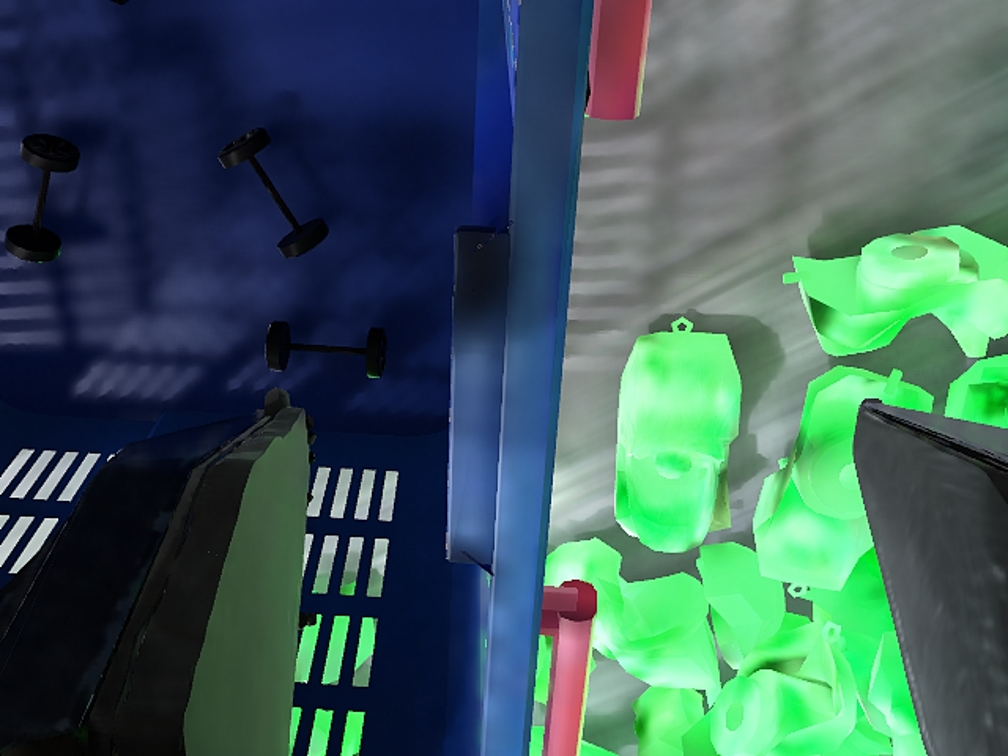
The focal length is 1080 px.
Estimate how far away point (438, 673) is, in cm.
21.7
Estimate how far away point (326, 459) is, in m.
0.278
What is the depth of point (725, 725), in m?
0.273
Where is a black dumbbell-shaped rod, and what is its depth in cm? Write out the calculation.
Position in the image: (309, 230)
Opposite edges: (238, 138), (311, 248)
Size in pixels = sqrt((311 - 238)**2 + (248 - 138)**2) = 132 px
Physical size ~ 2.9 cm
Distance = focal length * physical size / size in pixels = 1080 * 2.9 / 132 = 23.7 cm
